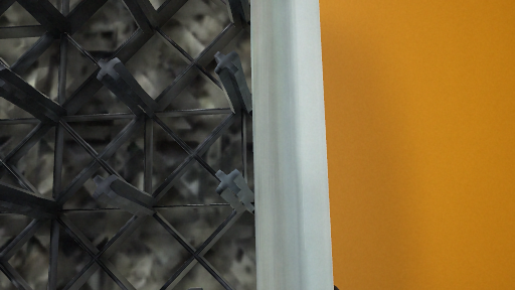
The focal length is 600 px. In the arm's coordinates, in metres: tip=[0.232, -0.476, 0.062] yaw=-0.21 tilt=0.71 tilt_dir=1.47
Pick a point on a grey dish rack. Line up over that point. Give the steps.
Grey dish rack: at (45, 210)
Going straight down, the gripper lands: below the picture
Offset right in the picture ~ -0.128 m
Offset up in the picture ~ 0.044 m
Picture right, in the arm's axes = (cos(yaw), sin(yaw)) = (cos(-0.21), sin(-0.21)) = (0.978, -0.208)
Picture up, in the arm's axes = (-sin(yaw), cos(yaw)) = (0.208, 0.978)
Move = offset right * picture right + offset up * picture up = -0.128 * (0.978, -0.208) + 0.044 * (0.208, 0.978) = (-0.116, 0.070) m
New position = tip + move = (0.232, -0.476) + (-0.116, 0.070) = (0.116, -0.406) m
Distance to move = sqrt((-0.116)**2 + 0.070**2) = 0.135 m
Lined up before moving (within 0.02 m)? 0.135 >= 0.02, so no
